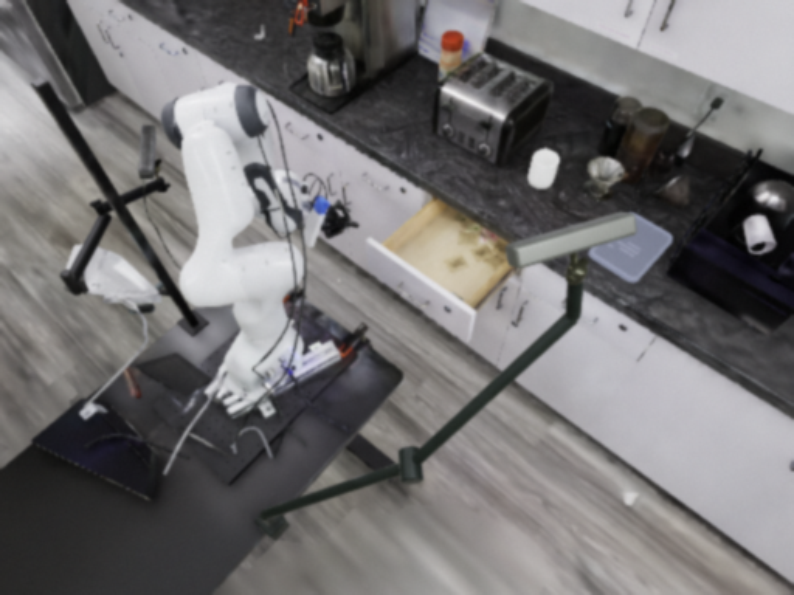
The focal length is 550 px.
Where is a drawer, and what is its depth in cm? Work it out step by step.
Location: (407, 259)
Opposite edges: (397, 229), (491, 297)
Size in the image = √((491 - 397)² + (297 - 229)²) = 116 px
Physical size ≈ 35.2 cm
Distance = focal length × physical size / size in the image = 550 × 35.2 / 116 = 166.9 cm
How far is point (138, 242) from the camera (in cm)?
122.4
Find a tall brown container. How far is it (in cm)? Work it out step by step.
Location: (642, 126)
Opposite edges: (623, 137), (654, 153)
Size in the image = √((654 - 623)² + (153 - 137)²) = 35 px
Physical size ≈ 9.9 cm
Distance = focal length × physical size / size in the image = 550 × 9.9 / 35 = 155.6 cm
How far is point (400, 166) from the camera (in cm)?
172.3
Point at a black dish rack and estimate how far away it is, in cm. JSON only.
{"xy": [697, 271], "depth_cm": 137.7}
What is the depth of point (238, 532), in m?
1.241
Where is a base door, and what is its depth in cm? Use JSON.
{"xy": [100, 30], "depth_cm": 269.0}
